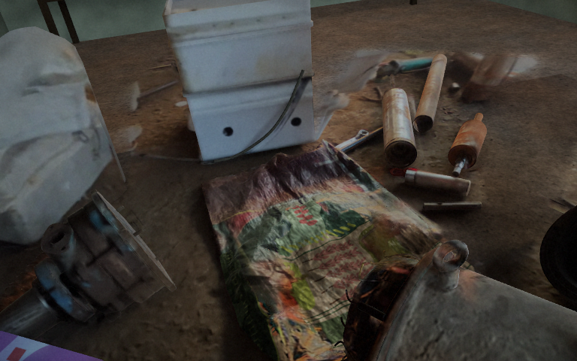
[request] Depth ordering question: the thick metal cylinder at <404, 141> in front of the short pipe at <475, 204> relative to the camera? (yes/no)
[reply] No
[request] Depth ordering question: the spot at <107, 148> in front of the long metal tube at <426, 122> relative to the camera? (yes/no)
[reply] Yes
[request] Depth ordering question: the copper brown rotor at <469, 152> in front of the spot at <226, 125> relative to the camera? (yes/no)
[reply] Yes
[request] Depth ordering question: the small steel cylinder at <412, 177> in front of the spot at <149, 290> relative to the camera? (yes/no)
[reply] No
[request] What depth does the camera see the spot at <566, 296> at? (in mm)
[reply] 765 millimeters
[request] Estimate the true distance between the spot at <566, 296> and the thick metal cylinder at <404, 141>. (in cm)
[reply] 62.2 centimeters
